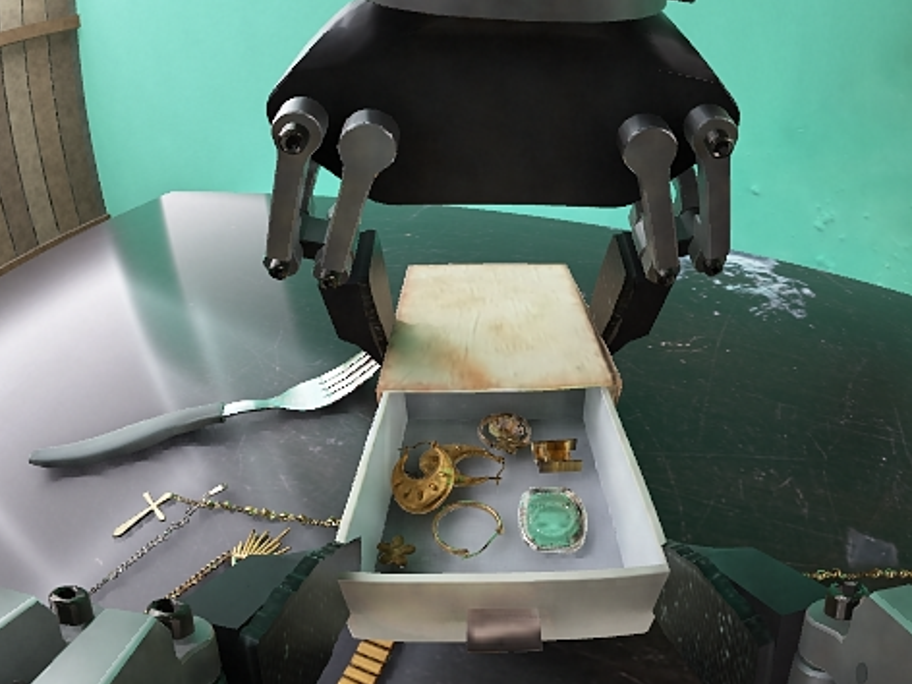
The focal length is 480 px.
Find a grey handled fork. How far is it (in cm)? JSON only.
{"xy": [298, 399], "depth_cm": 20.2}
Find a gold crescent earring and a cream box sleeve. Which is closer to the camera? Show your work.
Gold crescent earring: pixel (402, 489), depth ≈ 12.3 cm
Cream box sleeve: pixel (476, 352), depth ≈ 14.9 cm
Comparison: 12.3 < 14.9
Closer: gold crescent earring
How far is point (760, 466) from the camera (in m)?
0.17
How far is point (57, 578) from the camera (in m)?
0.11
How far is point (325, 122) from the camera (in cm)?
7.8
